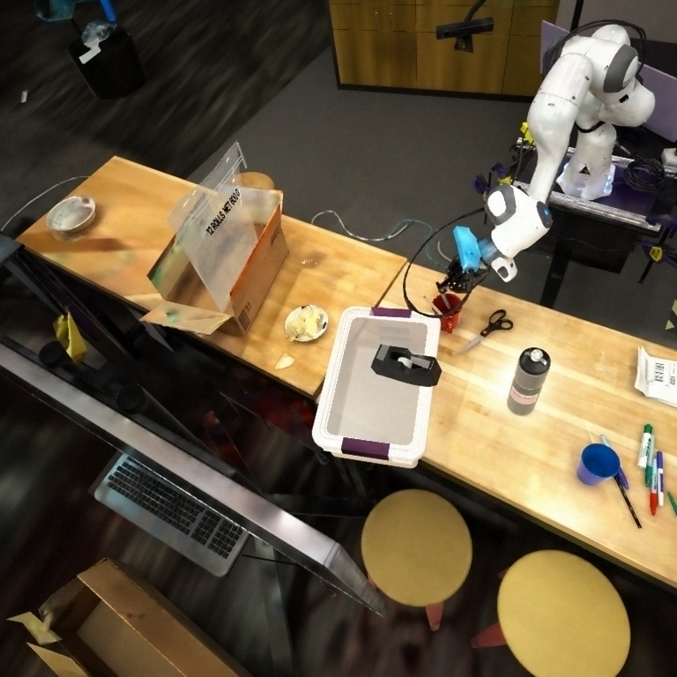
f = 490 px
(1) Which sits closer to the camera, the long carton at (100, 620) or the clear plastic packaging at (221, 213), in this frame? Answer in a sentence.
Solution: Looking at the long carton at (100, 620) and the clear plastic packaging at (221, 213), what sits nearer the lens is the clear plastic packaging.
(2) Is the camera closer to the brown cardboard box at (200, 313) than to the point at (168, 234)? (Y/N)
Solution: Y
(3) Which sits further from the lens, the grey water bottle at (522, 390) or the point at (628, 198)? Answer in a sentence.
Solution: From the camera's viewpoint, the farther of the point at (628, 198) and the grey water bottle at (522, 390) is the point at (628, 198).
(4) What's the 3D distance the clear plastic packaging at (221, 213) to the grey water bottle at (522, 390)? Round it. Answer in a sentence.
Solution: The segment joining the clear plastic packaging at (221, 213) and the grey water bottle at (522, 390) has a length of 1.0 m.
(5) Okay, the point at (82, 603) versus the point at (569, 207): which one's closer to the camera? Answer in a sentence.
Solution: When the point at (82, 603) and the point at (569, 207) are compared by distance to the camera, the closer is the point at (569, 207).
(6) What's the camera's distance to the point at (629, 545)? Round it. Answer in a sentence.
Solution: The picture puts the point at (629, 545) at a depth of 1.1 m.
